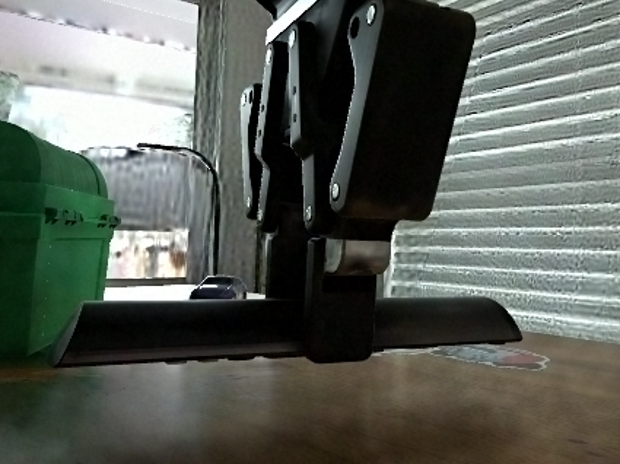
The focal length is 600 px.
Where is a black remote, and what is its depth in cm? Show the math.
Pixel: (117, 331)
Opposite edges: (58, 334), (303, 330)
Apparent span = √((303 − 58)² + (334 − 330)²) = 245 px
Physical span ≈ 6.7 cm
Depth = focal length × physical span ÷ apparent span = 600 × 6.7 ÷ 245 = 16.4 cm
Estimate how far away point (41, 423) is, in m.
0.16
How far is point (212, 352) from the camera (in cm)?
17.0
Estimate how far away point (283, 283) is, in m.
0.22
